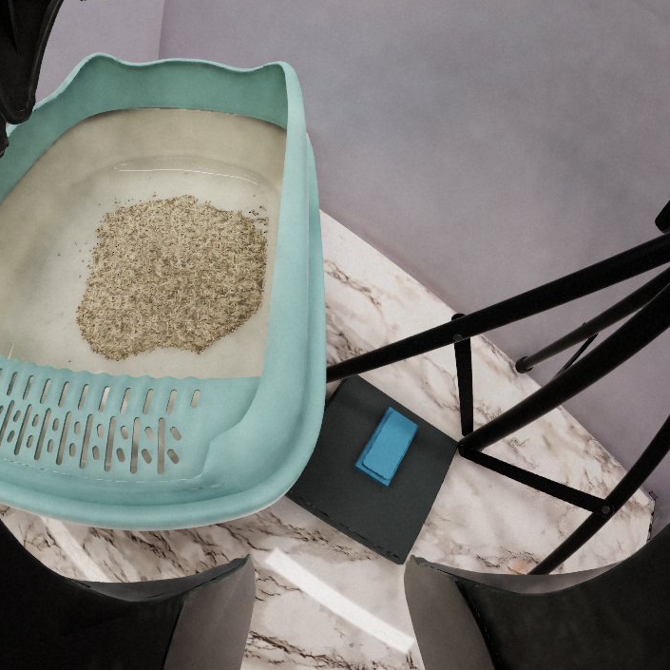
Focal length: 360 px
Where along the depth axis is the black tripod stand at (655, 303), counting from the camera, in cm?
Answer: 13.8 cm
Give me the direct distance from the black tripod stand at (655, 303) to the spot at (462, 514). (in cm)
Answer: 24.3 cm
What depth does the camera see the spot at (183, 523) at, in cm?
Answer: 15.2 cm
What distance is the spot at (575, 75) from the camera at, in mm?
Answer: 208 mm
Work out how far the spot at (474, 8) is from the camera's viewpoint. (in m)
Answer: 0.219 m
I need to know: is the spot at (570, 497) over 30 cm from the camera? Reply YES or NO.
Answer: NO
